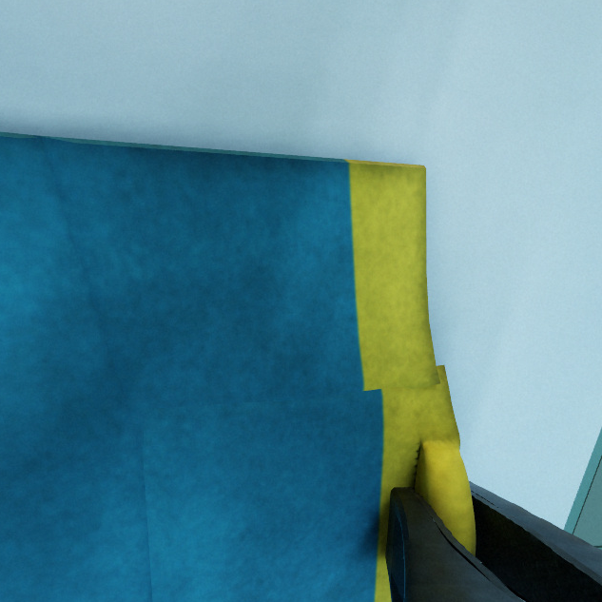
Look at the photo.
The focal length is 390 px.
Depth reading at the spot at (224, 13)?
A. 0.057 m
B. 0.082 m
B. 0.082 m
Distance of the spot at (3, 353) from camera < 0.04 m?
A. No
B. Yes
A. No
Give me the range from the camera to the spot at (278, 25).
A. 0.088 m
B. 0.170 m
A. 0.088 m
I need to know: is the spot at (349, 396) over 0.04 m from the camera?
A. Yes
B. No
A. Yes
